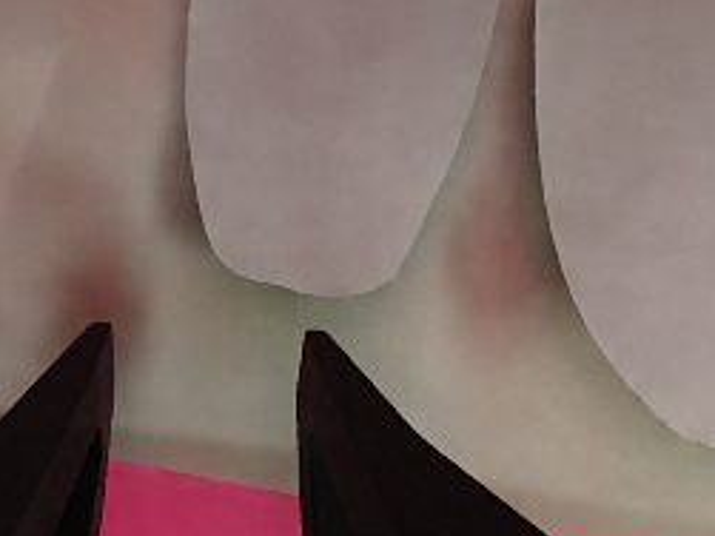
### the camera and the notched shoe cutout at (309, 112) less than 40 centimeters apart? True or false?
true

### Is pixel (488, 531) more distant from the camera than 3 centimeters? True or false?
true

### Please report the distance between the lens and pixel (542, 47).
approx. 16.1 centimeters

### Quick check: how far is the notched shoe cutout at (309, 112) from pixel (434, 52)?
approx. 2.7 centimeters

